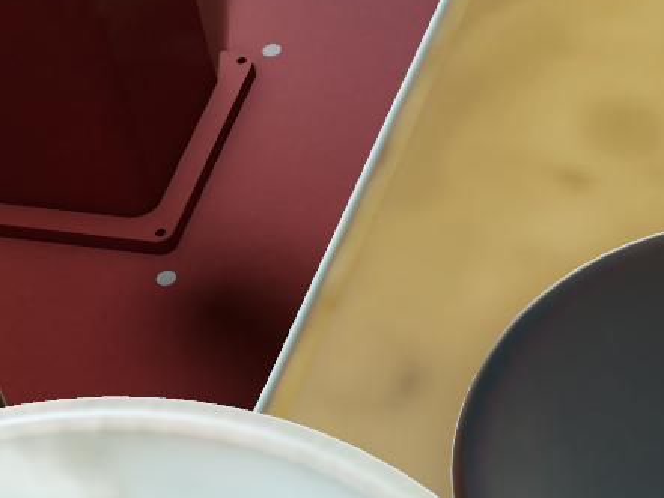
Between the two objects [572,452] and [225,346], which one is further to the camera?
[225,346]

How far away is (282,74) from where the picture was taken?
1.352 metres

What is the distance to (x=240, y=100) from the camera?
4.369 feet

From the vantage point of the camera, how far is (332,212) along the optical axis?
125.6 cm

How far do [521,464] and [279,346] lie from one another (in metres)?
0.938

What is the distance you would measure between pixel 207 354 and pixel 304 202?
12.9cm

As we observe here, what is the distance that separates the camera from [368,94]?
1326 millimetres

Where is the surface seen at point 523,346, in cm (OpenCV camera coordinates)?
(2.4, 1.3, 26.4)

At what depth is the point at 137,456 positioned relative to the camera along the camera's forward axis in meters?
0.204

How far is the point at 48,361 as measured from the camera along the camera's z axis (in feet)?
3.961

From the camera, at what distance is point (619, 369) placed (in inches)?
10.17

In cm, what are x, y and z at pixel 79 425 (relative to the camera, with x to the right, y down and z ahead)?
(-2.5, 1.7, 20.2)

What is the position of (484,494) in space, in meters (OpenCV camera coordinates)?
(0.018, 0.030, 0.250)

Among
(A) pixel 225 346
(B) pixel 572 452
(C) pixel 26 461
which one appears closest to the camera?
(C) pixel 26 461

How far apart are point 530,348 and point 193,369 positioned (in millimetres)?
930

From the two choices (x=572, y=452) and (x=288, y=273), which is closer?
(x=572, y=452)

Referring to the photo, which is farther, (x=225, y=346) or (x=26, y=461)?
(x=225, y=346)

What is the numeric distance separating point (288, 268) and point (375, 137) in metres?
0.118

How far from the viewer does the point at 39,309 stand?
123.8 cm

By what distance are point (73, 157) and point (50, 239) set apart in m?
0.065

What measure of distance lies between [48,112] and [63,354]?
142mm

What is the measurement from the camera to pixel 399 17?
4.506ft

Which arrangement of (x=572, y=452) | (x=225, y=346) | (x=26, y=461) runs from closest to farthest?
(x=26, y=461) → (x=572, y=452) → (x=225, y=346)
